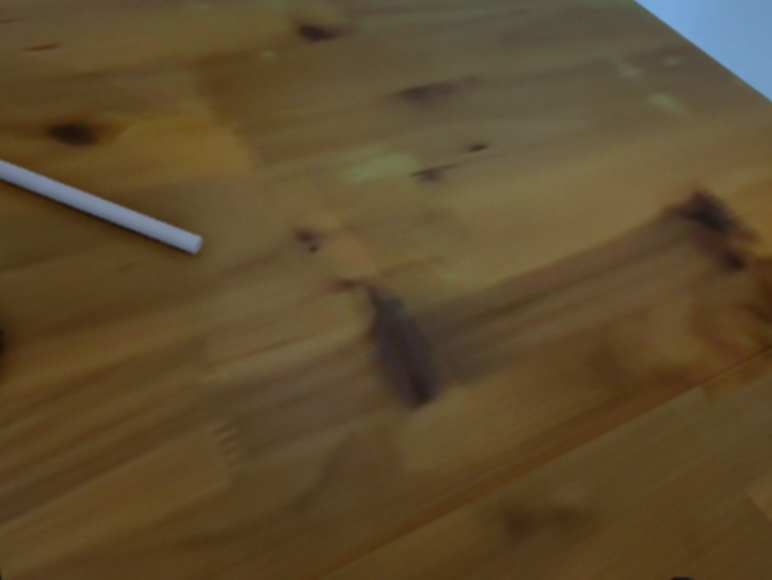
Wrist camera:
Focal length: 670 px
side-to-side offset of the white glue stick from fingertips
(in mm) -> 77 millimeters left
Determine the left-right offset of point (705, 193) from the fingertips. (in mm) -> 193 millimeters right
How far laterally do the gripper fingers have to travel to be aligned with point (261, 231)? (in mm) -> 33 millimeters left
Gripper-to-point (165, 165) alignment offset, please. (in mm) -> 79 millimeters left, 29 millimeters up
